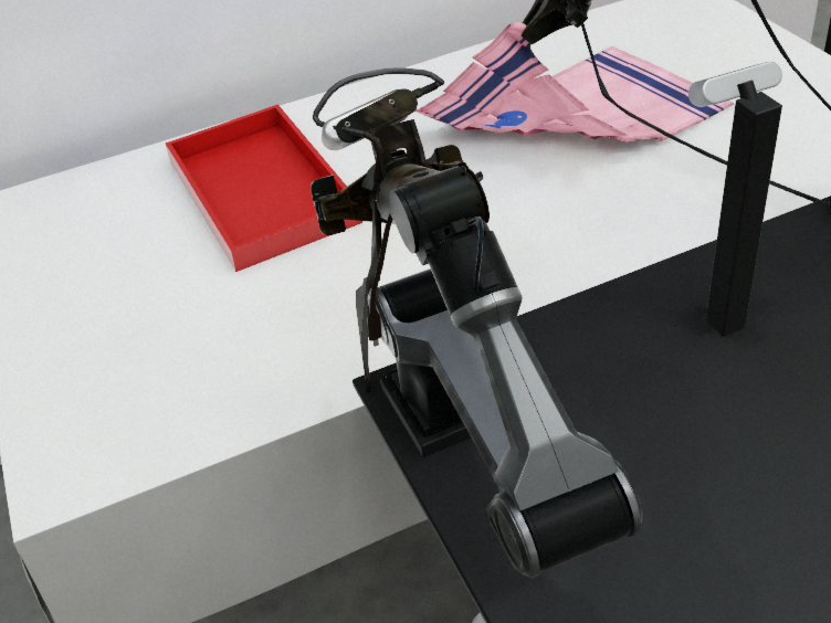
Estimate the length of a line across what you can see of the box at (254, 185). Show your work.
Physical span ≈ 20.2 cm
Endpoints: (198, 208), (324, 159)
Span in pixels = √((324 - 198)² + (208 - 159)²) = 135 px
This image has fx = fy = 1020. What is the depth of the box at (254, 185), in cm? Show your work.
Depth = focal length × physical span / span in pixels = 1020 × 20.2 / 135 = 152.6 cm
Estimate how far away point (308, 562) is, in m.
1.30
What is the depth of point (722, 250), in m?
1.05
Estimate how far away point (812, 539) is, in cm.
90.3
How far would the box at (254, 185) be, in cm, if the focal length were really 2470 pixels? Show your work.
Depth = focal length × physical span / span in pixels = 2470 × 20.2 / 135 = 369.6 cm
